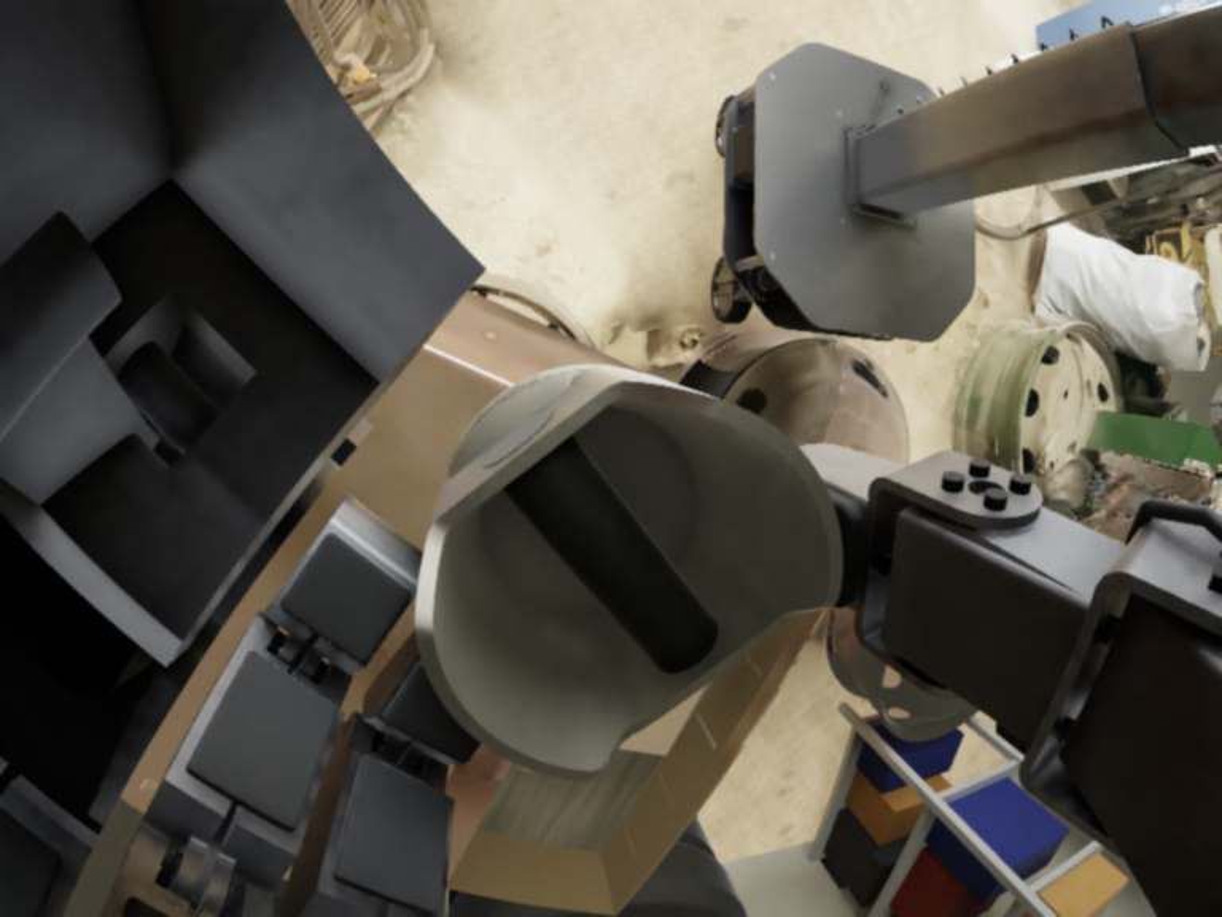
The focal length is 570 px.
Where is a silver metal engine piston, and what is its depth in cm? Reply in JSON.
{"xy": [702, 554], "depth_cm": 13.1}
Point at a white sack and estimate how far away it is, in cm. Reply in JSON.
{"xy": [1162, 322], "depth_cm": 107.6}
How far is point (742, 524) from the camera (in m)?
0.120
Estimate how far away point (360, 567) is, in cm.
9.9
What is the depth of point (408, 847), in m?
0.082
